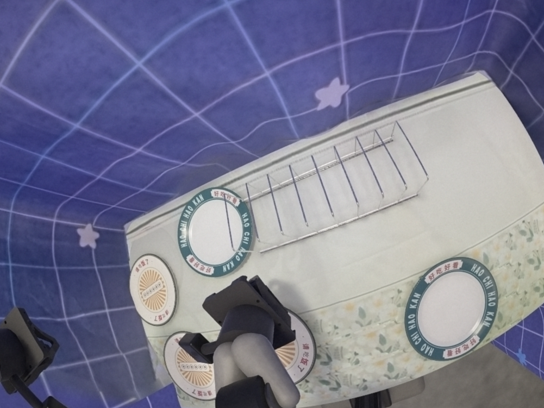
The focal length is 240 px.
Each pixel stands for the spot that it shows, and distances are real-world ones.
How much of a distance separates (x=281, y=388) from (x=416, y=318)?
28.1 cm

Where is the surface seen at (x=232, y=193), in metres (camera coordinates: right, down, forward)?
(-0.077, -0.021, 0.466)

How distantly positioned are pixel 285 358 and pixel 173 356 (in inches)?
11.09

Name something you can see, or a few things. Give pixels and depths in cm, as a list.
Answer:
- metal wire plate rack (293, 240): 40.3 cm
- orange sunburst plate (144, 289): 52.3 cm
- green rimmed white plate (452, 309): 29.8 cm

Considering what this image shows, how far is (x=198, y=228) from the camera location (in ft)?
1.626

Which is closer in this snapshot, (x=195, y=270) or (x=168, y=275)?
(x=195, y=270)

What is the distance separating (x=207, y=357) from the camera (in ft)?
0.815

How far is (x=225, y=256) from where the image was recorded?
1.510ft

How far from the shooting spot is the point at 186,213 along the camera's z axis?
1.643 ft

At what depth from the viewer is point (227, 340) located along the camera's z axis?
0.679 ft

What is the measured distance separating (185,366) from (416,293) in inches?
19.91

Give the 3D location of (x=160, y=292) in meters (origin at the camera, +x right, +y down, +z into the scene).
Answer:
(-0.264, 0.209, 0.503)

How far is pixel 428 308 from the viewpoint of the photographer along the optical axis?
0.315 meters

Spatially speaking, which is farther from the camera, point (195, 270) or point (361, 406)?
point (361, 406)

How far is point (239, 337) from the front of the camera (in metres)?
0.200

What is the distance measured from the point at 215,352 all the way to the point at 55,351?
0.763 ft

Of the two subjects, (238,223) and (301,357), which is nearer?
(301,357)

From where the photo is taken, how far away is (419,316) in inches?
12.44
